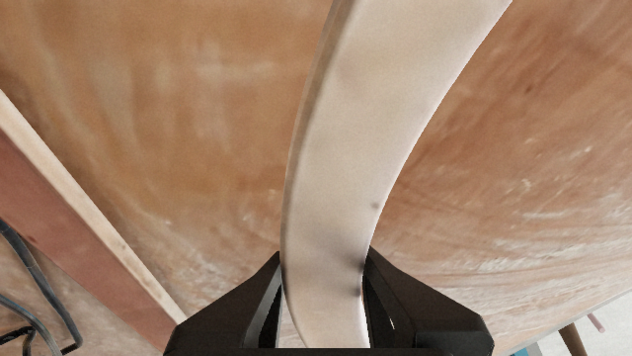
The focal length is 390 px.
What's nearer the camera in this picture, the reddish-brown wood strip at 119,282 or the black power cord at 21,331?
[a] the black power cord [b] the reddish-brown wood strip
Answer:
b
Roughly how far is the reddish-brown wood strip at 119,282 from the black power cord at 21,331 in the actual scene?
[a] 32.6 centimeters [b] 16.8 centimeters
Answer:
b
How far is the spot at 30,182 from me, looking through this camera?
[a] 9.9 centimeters [b] 21.4 centimeters [c] 4.5 centimeters [d] 2.1 centimeters
Answer:
b
Any idea how far the black power cable at 50,297 is from the spot at 360,106?
[a] 39.4 centimeters [b] 24.3 centimeters
Answer:
a
I'd like to know the distance between the spot at 30,182 and the spot at 433,305.
[a] 39.4 centimeters [b] 22.2 centimeters
Answer:
b
